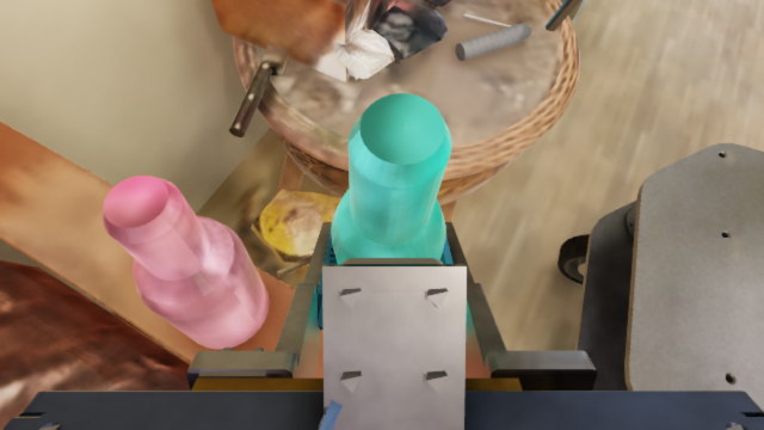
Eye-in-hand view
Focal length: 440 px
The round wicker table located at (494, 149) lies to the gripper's right.
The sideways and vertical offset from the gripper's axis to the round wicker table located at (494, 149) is 14 cm right and 10 cm down.
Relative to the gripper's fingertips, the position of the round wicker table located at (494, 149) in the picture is higher.
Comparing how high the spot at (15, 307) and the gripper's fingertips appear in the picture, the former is lower.
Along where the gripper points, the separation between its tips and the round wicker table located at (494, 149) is 38 cm.
